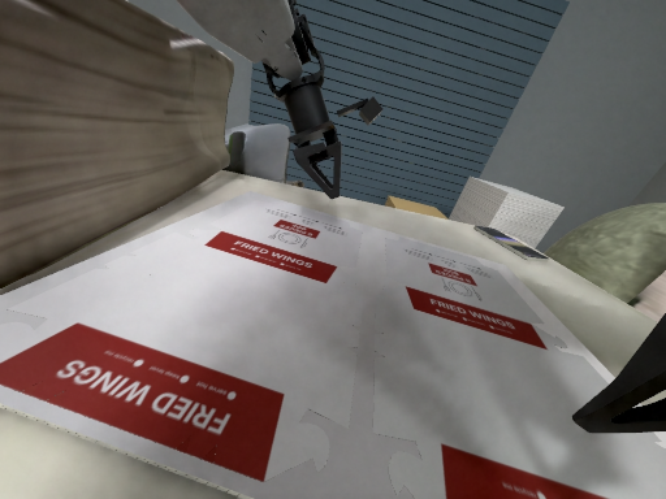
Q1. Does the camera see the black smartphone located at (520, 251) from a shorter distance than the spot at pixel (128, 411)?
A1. no

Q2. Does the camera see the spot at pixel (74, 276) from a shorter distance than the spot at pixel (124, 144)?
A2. yes

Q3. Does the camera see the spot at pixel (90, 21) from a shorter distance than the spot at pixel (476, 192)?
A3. yes

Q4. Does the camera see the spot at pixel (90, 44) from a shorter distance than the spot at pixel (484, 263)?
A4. yes

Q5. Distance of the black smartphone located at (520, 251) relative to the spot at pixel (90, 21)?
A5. ~73 cm

